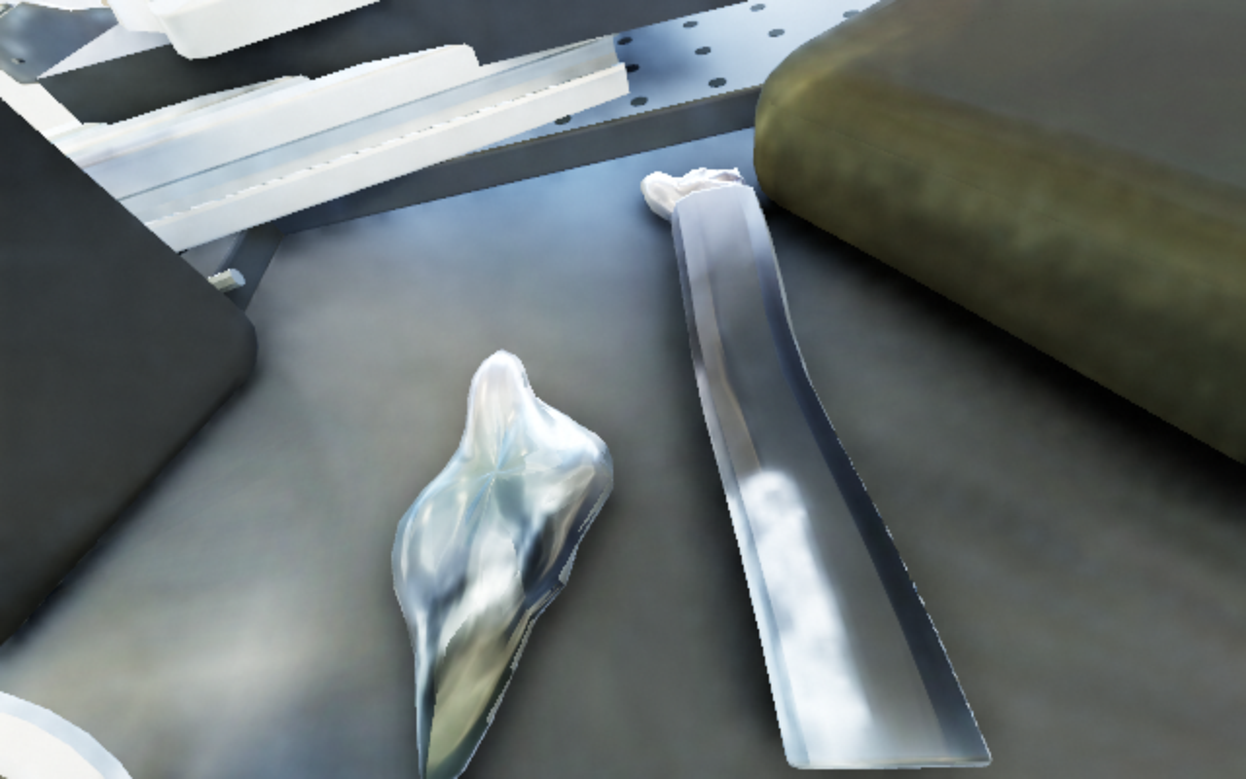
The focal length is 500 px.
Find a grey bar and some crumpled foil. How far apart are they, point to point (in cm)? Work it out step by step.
Grey bar: pixel (894, 670), depth ≈ 5.7 cm
Crumpled foil: pixel (493, 557), depth ≈ 8.2 cm
Difference across the image ≈ 5.3 cm
Depth difference = 8.2 - 5.7 = 2.5 cm
Total distance = √(difference across the image² + depth difference²) = √(5.3² + 2.5²) = 5.9 cm
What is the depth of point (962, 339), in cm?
10.2
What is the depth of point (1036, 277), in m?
0.082
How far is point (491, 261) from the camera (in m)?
0.147
